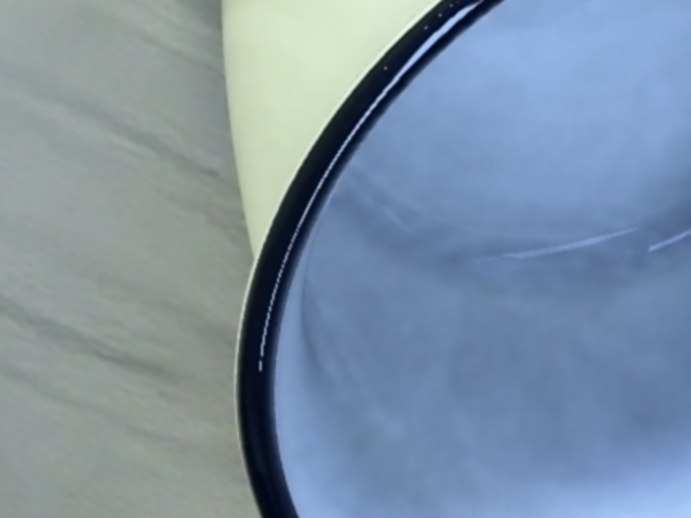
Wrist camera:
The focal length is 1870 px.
Q: Pixel (324, 137) is how far from pixel (523, 71)?
1. 9 cm
2. 13 cm
A: 1
Q: Pixel (29, 334) is how far from pixel (675, 489)?
1. 4 cm
2. 9 cm
3. 6 cm
4. 3 cm
A: 2
Q: Pixel (597, 419) is how far from pixel (355, 478)?
1. 8 cm
2. 5 cm
A: 2
Q: I need to know: is pixel (523, 71) over 30 cm from the camera?
1. Yes
2. No
A: 2
